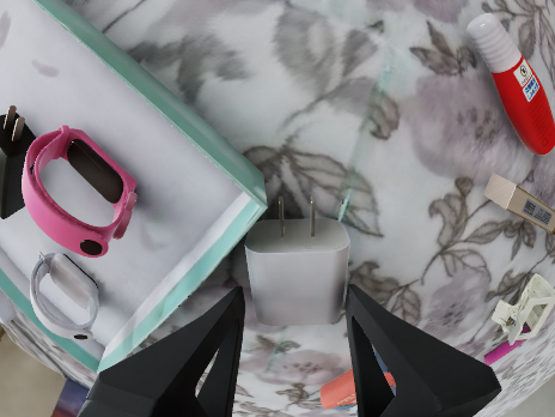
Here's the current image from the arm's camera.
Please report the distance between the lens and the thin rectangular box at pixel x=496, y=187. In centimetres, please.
Around 9.8 cm.
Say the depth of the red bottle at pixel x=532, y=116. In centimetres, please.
Around 7.1 cm.
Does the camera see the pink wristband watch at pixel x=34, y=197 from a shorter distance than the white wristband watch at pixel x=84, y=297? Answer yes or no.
Yes
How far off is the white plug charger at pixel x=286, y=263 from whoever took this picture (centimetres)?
About 9.5 cm.
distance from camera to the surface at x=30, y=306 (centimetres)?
14.3 cm, roughly.
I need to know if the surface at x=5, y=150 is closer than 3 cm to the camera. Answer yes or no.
No
